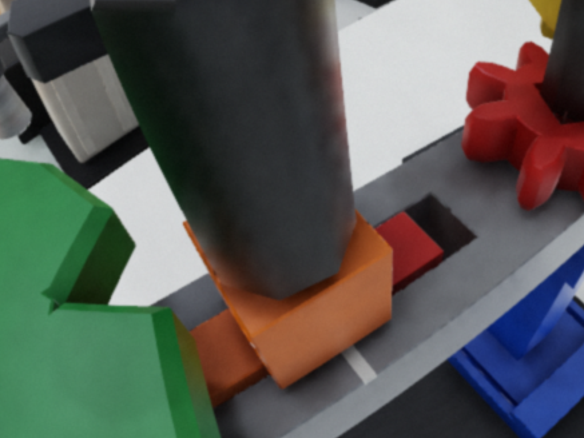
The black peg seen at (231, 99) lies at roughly three centimetres from the camera.
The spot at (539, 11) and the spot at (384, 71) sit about twenty-four centimetres from each other.
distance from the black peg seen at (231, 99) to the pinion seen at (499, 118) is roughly six centimetres
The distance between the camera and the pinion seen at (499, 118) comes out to seven centimetres.
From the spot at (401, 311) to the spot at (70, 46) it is six centimetres.
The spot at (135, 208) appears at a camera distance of twenty-seven centimetres.
